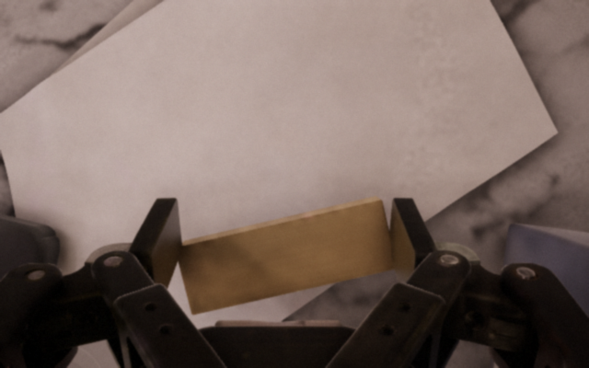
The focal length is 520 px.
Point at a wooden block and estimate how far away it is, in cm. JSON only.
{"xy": [323, 243], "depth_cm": 18.3}
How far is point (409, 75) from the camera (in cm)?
22.9
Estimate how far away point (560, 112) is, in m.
0.231
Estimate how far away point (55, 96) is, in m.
0.242
